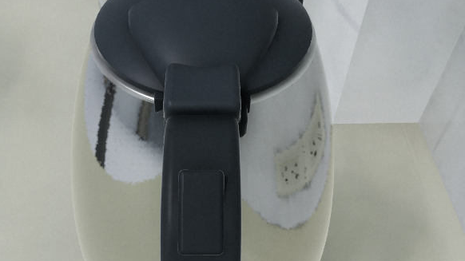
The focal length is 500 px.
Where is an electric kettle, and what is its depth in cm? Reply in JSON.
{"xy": [186, 237], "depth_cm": 14.9}
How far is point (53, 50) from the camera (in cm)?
56.0
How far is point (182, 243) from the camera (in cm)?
14.9
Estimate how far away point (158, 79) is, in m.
0.19
